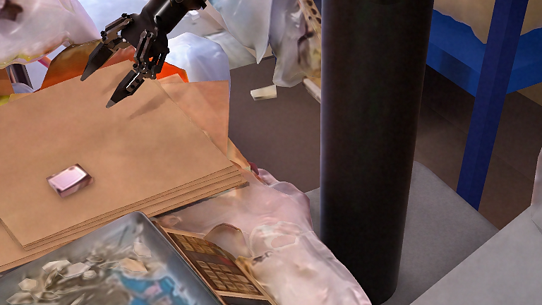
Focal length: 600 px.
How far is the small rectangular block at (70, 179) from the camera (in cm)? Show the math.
True size ≈ 4.7 cm
Endpoints: (53, 188), (86, 171)
Size in the image = √((86 − 53)² + (188 − 171)²) = 37 px
Distance from the camera = focal length × true size / size in the image = 600 × 4.7 / 37 = 76.2 cm
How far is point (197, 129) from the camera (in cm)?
86.8
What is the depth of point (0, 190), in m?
0.781
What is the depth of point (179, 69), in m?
1.143
